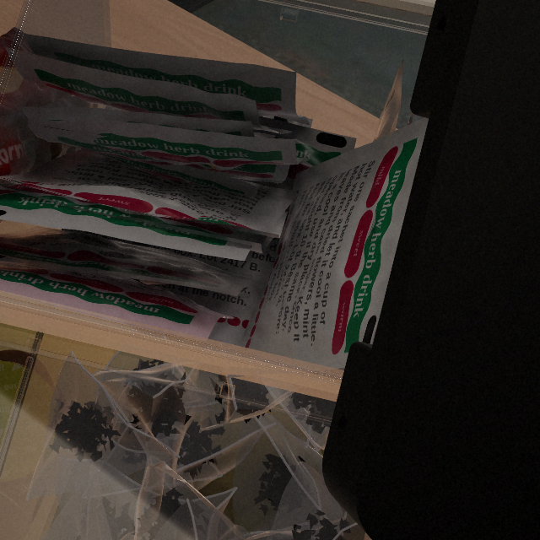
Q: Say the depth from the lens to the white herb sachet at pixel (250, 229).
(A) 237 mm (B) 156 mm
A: A
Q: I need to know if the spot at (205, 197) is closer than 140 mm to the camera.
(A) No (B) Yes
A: A
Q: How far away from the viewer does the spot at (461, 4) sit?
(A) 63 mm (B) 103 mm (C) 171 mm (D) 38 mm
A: B
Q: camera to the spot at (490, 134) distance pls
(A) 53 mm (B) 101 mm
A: B
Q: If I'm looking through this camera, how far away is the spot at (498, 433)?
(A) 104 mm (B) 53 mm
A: A
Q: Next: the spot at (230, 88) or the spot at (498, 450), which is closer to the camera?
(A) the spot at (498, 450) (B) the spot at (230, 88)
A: A
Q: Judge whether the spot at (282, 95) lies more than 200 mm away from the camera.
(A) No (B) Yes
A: B
